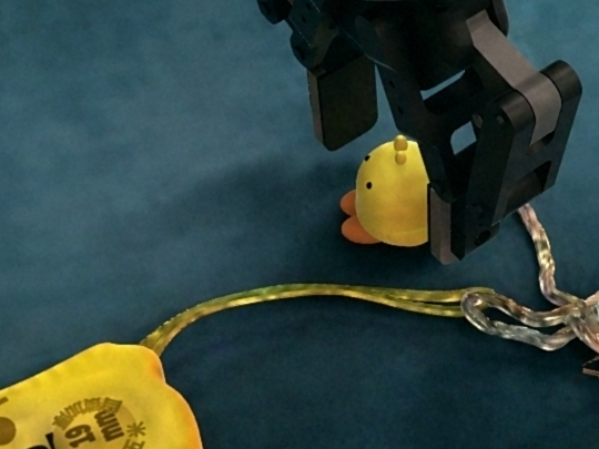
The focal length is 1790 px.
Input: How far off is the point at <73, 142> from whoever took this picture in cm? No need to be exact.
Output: 64 cm.
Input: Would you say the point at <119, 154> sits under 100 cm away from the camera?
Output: Yes.
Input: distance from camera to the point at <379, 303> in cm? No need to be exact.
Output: 59 cm.
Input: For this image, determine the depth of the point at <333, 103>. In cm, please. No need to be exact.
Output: 59 cm.
